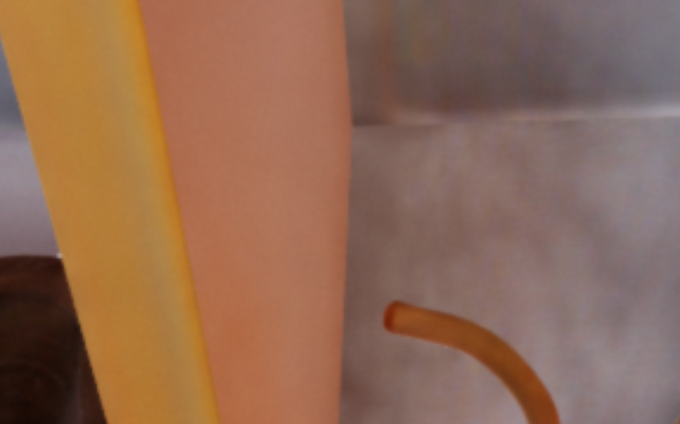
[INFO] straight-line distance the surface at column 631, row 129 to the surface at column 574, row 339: 11.9 centimeters.
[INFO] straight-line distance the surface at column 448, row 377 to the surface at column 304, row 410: 12.6 centimeters.
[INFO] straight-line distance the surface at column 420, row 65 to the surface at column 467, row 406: 15.9 centimeters.
